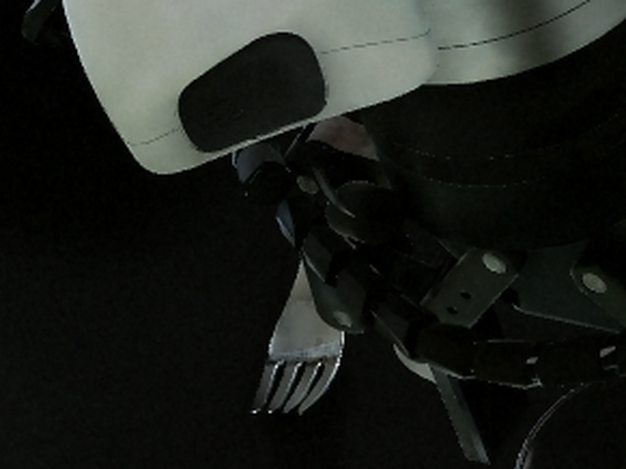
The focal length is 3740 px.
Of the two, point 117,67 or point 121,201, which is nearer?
point 117,67

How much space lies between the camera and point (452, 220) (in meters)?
0.807

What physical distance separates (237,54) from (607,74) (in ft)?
0.264

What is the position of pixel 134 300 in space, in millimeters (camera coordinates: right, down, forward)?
(-55, 20, 1162)

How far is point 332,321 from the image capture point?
0.905m

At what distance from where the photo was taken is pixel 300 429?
1.102 meters

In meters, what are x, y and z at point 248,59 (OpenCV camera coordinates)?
(-0.013, -0.035, 0.753)

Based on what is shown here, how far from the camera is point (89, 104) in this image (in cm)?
123.5

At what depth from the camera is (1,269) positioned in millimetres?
1189

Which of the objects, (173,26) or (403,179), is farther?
(403,179)

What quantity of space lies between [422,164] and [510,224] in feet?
0.076

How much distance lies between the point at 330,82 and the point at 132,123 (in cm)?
4.1

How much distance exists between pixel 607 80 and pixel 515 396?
0.545 ft

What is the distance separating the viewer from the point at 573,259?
84.2cm

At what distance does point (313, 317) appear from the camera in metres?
1.129

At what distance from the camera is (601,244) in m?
0.832

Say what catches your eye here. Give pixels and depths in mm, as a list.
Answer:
- fork (302, 332): 1127 mm

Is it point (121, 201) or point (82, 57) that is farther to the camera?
point (121, 201)
